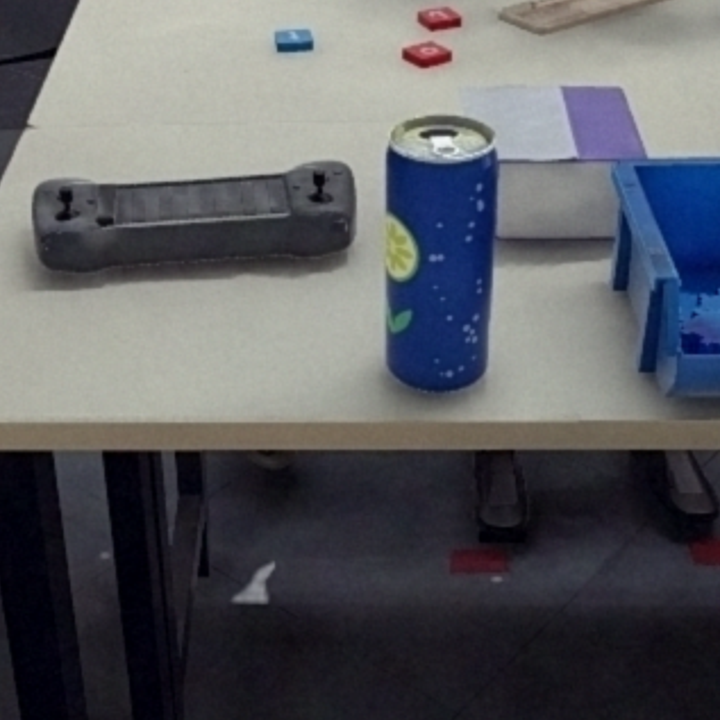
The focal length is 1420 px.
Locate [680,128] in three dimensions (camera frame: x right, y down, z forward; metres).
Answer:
(0.241, -0.176, 1.084)

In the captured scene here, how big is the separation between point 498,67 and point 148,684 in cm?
65.1

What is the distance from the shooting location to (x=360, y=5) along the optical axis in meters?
1.329

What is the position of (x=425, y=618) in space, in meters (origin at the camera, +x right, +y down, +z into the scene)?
(0.077, 0.310, 1.752)

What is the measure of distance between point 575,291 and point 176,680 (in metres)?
0.754

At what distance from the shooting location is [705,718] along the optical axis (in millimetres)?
1628

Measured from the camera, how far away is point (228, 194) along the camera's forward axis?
92.6 cm

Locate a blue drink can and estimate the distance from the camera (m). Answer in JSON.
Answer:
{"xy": [444, 166], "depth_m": 0.713}

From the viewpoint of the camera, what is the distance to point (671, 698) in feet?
5.420

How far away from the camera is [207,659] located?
169.2 cm

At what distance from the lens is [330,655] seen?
5.579 ft

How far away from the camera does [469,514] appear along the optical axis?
191.6 centimetres

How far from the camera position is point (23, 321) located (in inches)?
33.65

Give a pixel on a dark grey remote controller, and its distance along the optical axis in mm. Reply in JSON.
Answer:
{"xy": [176, 212], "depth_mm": 903}

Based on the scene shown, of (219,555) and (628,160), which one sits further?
(219,555)

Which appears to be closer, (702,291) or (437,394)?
(437,394)

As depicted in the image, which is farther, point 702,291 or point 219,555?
point 219,555

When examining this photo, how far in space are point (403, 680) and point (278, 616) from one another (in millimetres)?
178

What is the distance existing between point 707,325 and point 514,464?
3.687 ft
